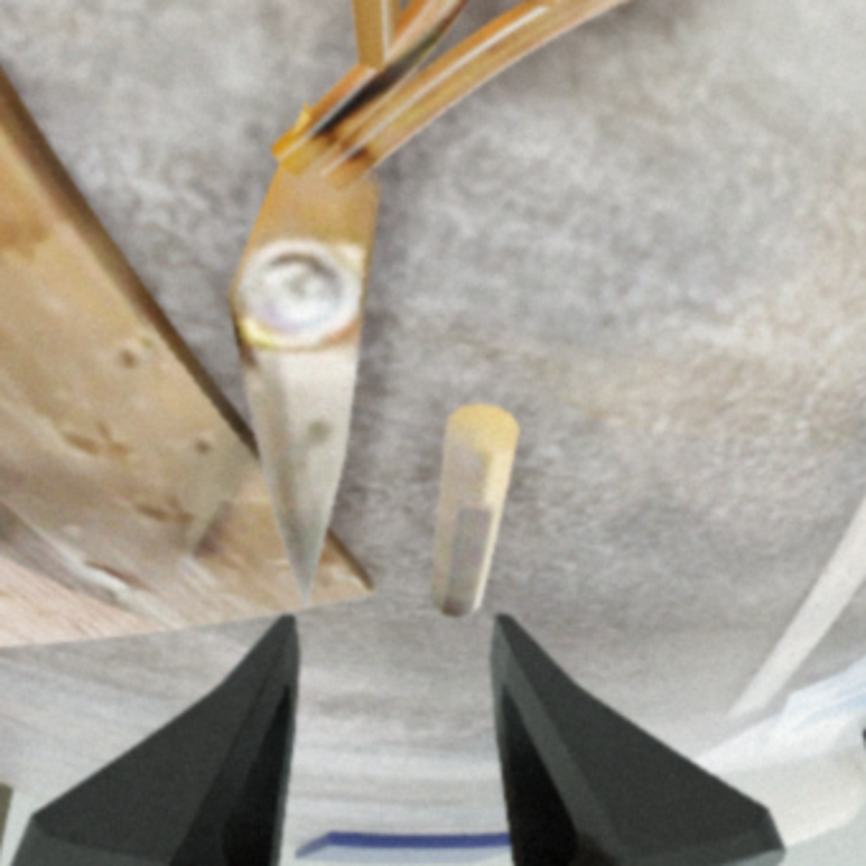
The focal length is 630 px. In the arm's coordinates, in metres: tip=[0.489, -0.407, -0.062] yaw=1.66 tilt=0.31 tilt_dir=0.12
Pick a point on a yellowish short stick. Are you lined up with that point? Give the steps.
Yellowish short stick: at (457, 587)
Going straight down, the gripper lands at: (392, 524)
Offset right in the picture: about 0.015 m
Offset up in the picture: about -0.007 m
Picture right, in the arm's axes = (cos(yaw), sin(yaw)) = (cos(1.66), sin(1.66)) = (-0.089, 0.996)
Picture up, in the arm's axes = (-sin(yaw), cos(yaw)) = (-0.996, -0.089)
Move = offset right * picture right + offset up * picture up = 0.015 * (-0.089, 0.996) + (-0.007) * (-0.996, -0.089) = (0.006, 0.016) m
Goal = tip + move = (0.489, -0.407) + (0.006, 0.016) = (0.495, -0.391) m
Distance to move = sqrt(0.006^2 + 0.016^2) = 0.017 m
Lined up (within 0.02 m)? 0.017 < 0.02, so yes
